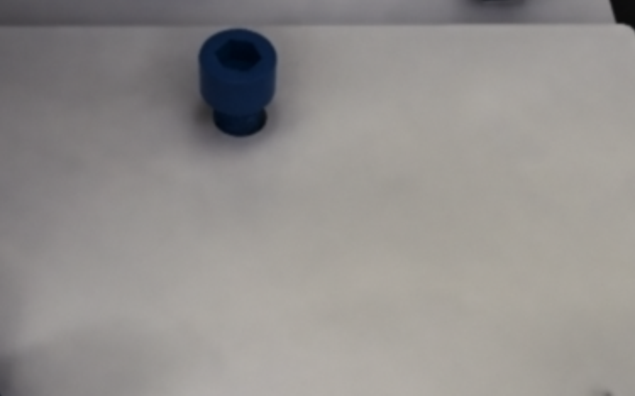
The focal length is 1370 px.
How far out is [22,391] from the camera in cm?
20.0

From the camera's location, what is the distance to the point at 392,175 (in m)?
0.23

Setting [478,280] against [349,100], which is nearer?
[478,280]

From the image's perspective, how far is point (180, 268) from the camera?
21.5 centimetres

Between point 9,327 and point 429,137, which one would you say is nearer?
point 9,327

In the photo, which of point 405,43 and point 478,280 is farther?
point 405,43

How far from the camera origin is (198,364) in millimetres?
204

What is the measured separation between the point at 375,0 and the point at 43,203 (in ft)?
0.29

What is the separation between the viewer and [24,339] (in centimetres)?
20.5

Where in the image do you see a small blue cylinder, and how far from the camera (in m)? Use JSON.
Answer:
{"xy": [227, 83], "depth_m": 0.222}

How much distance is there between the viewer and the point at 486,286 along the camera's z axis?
0.709ft

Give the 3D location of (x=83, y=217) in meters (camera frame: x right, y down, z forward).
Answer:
(-0.037, 0.003, 0.221)

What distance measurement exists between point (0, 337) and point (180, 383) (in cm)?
2.8

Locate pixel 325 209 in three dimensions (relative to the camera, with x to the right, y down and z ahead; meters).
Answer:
(0.001, 0.002, 0.224)

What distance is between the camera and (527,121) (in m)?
0.24

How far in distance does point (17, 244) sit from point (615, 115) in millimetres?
105

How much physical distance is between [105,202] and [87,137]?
14 millimetres

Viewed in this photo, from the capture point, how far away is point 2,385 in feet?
0.66
